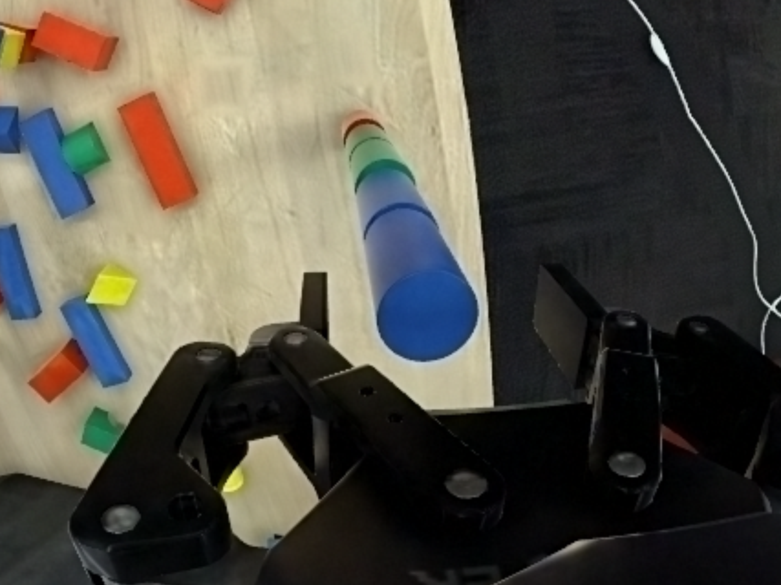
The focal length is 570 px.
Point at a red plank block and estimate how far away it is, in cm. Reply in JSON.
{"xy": [147, 114], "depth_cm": 41.6}
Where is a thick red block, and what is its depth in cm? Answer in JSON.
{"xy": [63, 28], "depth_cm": 37.9}
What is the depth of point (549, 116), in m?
1.277
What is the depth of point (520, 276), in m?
1.419
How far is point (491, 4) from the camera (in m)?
1.193
